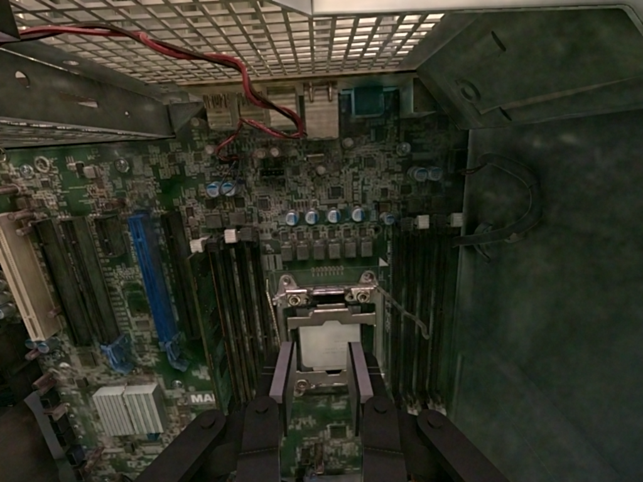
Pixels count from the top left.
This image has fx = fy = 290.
Q1. Which is closer to the gripper's jaws: the silver cpu, or the ram stick near (217, 369)?
A1. silver cpu

Q2. Which is closer to the gripper's jaws: the spot at (43, 418), or the spot at (498, 218)?
A2. spot at (498, 218)

Q3. The spot at (417, 156): lateral and vertical shift needed to align the TCP (mm)? Positive means right and up.
A3. 59, 102

Q4. how far forward along the tool axis is the spot at (417, 156) relative to the finger tips
(Unit: mm)
A4. 59

